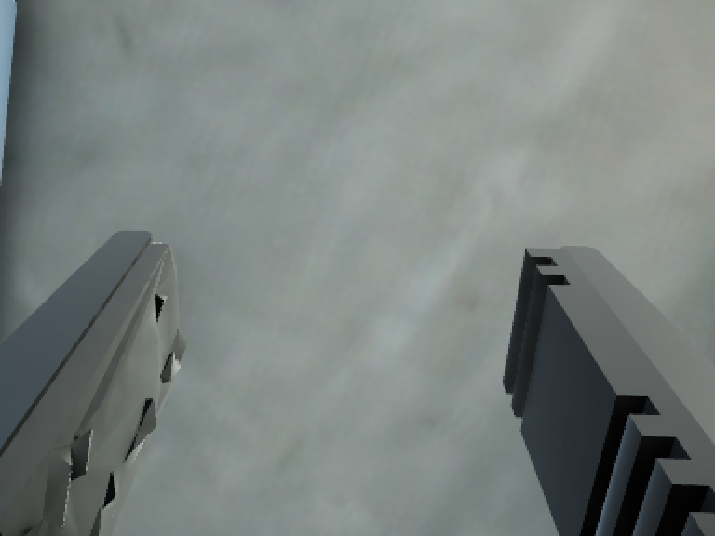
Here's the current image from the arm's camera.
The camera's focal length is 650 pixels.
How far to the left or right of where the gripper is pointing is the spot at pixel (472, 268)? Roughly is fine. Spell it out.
Right three centimetres.
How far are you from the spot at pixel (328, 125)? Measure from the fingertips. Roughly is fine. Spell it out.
Nine centimetres.
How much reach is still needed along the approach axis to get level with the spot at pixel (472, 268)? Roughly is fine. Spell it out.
Eight centimetres.
